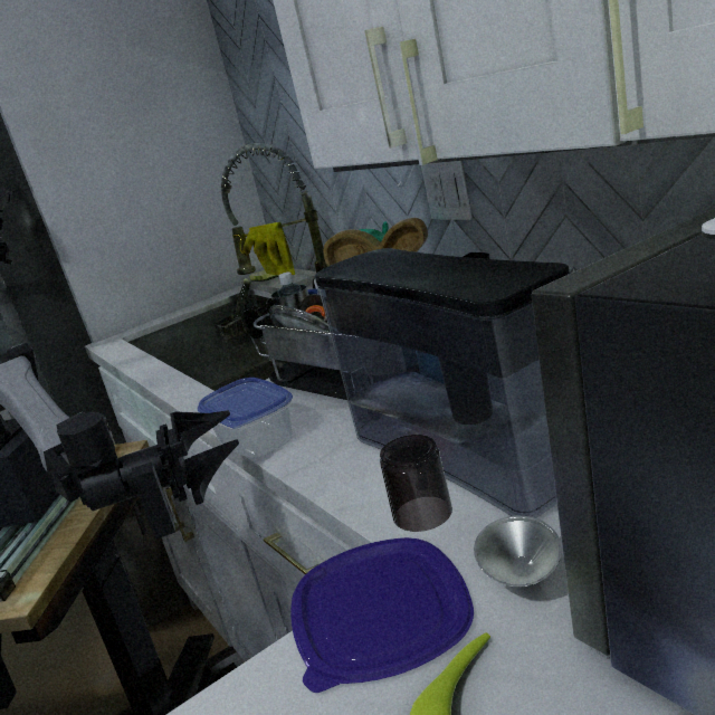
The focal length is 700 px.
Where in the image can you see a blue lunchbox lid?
(249, 403)

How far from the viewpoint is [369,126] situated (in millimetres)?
1009

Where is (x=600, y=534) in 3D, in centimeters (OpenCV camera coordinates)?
(17.8, 13.0, 51.3)

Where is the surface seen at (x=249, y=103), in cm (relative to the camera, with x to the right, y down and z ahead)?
(-30.2, -71.2, 196.2)

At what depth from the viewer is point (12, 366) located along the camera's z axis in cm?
103.7

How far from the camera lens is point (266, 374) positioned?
2065 mm

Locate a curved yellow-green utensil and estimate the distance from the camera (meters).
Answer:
(437,694), 0.565 meters

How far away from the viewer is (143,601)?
2.20m

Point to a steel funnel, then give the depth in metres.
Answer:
(513, 537), 0.716 metres

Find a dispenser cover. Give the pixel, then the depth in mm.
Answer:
(469, 295), 713 mm

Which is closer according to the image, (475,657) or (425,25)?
(475,657)

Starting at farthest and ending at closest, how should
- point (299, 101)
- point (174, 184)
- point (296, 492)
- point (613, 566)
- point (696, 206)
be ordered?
point (174, 184), point (299, 101), point (696, 206), point (296, 492), point (613, 566)

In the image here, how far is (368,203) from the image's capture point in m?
1.68

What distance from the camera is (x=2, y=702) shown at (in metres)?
1.19

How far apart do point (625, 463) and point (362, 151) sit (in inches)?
27.99

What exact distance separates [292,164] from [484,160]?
577mm

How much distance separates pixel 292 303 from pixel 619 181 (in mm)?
585

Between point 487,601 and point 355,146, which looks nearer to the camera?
point 487,601

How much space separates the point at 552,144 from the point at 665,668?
20.46 inches

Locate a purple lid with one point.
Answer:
(401, 592)

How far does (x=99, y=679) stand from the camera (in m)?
2.06

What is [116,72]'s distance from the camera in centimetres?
182.4
